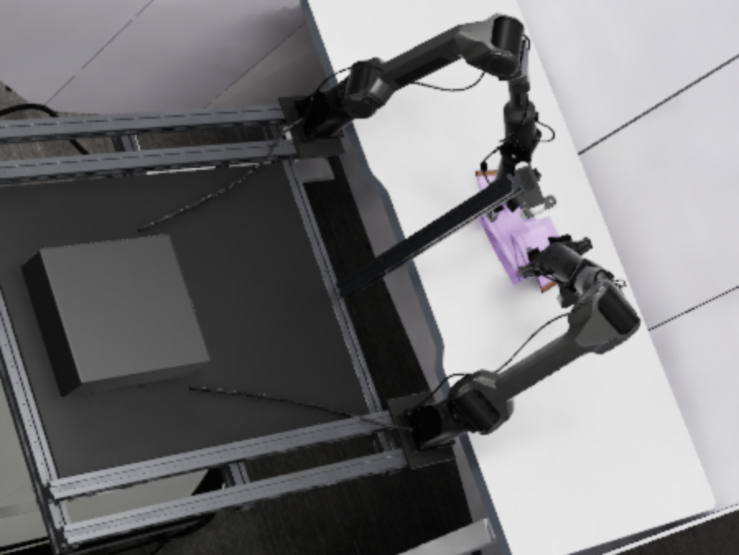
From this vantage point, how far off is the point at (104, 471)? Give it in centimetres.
277
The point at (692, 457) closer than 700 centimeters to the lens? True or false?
true
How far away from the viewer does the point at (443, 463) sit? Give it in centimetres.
425
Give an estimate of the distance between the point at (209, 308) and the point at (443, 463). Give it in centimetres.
133
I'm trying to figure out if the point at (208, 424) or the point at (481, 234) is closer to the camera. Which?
point at (208, 424)
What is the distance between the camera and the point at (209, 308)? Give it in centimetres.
306
